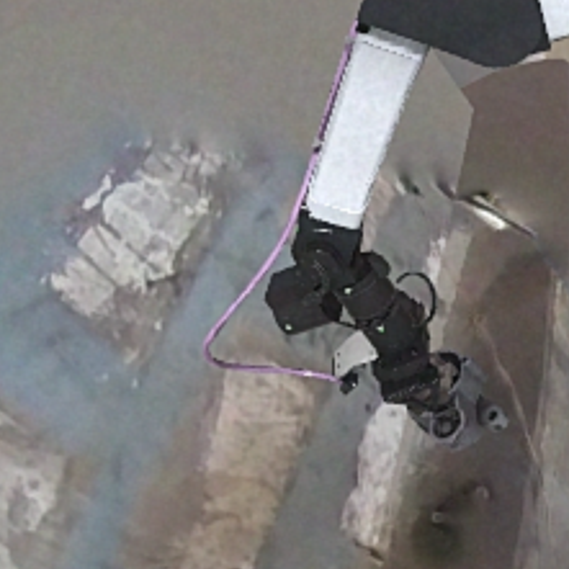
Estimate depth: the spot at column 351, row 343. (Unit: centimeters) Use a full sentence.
The depth of the spot at column 351, row 343 is 58.0 centimeters.
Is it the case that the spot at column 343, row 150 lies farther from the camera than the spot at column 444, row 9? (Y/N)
Y
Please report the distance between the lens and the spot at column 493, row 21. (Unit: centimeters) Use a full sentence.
The spot at column 493, row 21 appears at a camera distance of 27.0 centimeters.
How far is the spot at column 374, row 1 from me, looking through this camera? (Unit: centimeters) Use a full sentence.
The scene depth at the spot at column 374, row 1 is 28.2 centimeters.
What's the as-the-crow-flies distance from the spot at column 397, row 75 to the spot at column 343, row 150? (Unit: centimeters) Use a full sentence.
The spot at column 397, row 75 and the spot at column 343, row 150 sit about 7.9 centimeters from each other.
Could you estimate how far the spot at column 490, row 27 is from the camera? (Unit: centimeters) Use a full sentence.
The spot at column 490, row 27 is at a depth of 27.3 centimeters.
